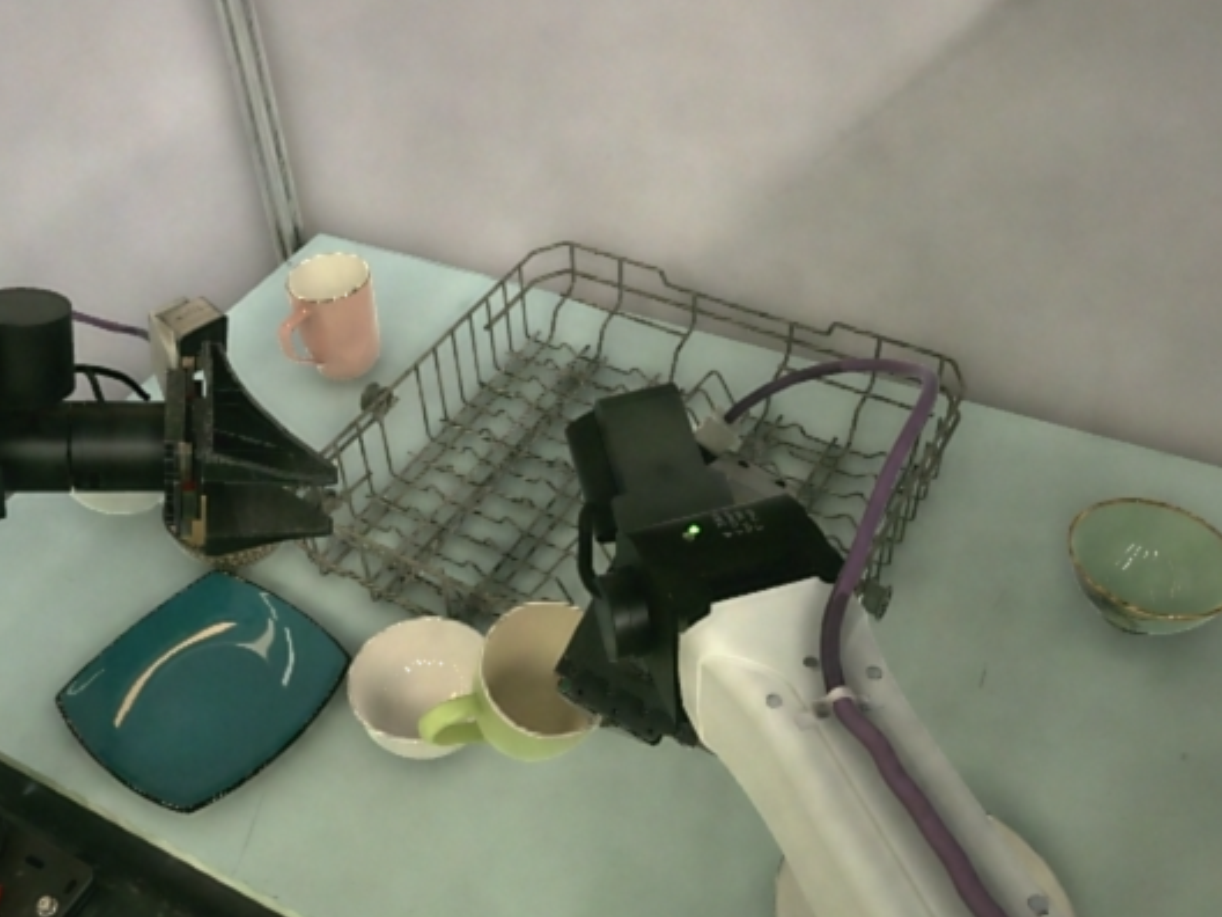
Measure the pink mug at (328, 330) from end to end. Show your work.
True span: about 12.6 cm
Opposite edges: (328, 252), (328, 377)
Apparent span = 377 - 252 = 125 px
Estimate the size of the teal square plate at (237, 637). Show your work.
True span: about 18.6 cm
Opposite edges: (115, 777), (289, 604)
Apparent span = sqrt((289 - 115)^2 + (777 - 604)^2) = 245 px
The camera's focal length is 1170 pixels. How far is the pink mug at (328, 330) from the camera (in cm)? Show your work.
Distance = focal length * true span / apparent span = 1170 * 12.6 / 125 = 117.9 cm
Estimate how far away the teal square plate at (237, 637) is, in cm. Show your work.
Distance = focal length * true span / apparent span = 1170 * 18.6 / 245 = 88.8 cm
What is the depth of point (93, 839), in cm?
85.7
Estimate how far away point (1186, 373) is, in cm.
101.5
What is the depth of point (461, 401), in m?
1.170
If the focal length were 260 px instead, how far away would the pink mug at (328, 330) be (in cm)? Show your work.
Distance = focal length * true span / apparent span = 260 * 12.6 / 125 = 26.2 cm
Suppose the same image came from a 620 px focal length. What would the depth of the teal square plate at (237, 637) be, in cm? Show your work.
Distance = focal length * true span / apparent span = 620 * 18.6 / 245 = 47.1 cm
